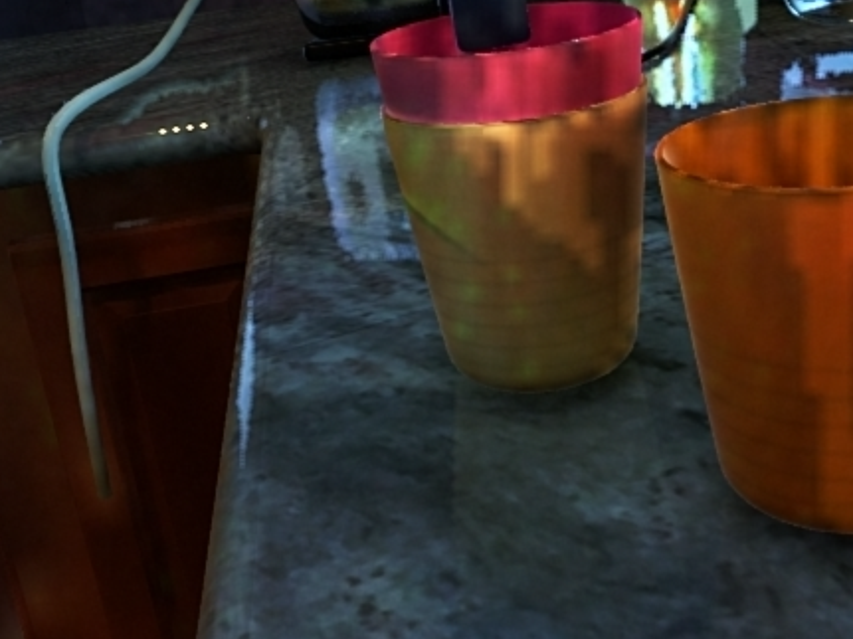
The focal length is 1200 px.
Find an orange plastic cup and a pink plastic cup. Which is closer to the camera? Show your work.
Orange plastic cup: pixel (820, 355), depth: about 24.2 cm
Pink plastic cup: pixel (553, 80), depth: about 30.8 cm
Depths: 24.2 < 30.8
Answer: orange plastic cup
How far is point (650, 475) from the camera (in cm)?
30.2
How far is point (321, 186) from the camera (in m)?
0.60
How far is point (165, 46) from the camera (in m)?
1.01
